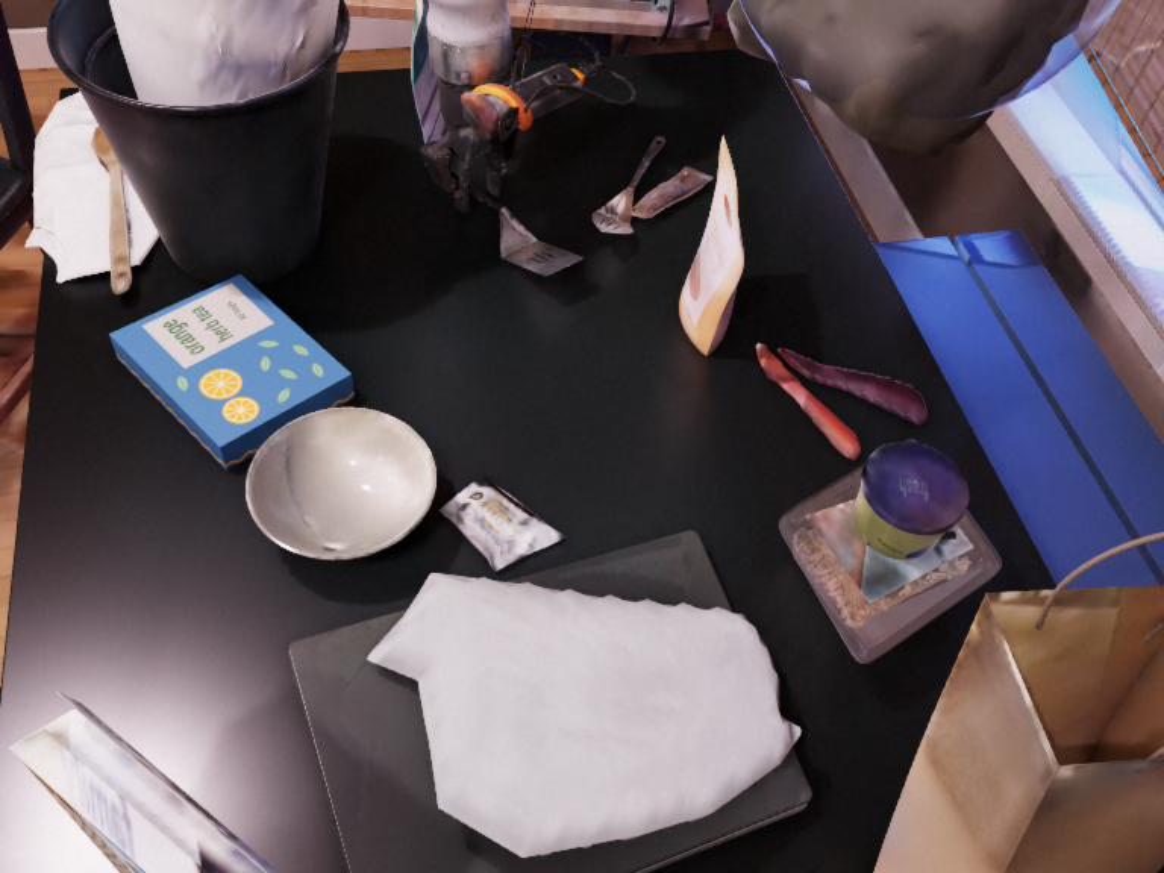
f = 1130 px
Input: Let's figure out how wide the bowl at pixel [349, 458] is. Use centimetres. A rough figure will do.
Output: Roughly 17 centimetres.
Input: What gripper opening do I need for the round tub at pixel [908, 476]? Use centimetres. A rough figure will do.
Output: Somewhere near 9 centimetres.
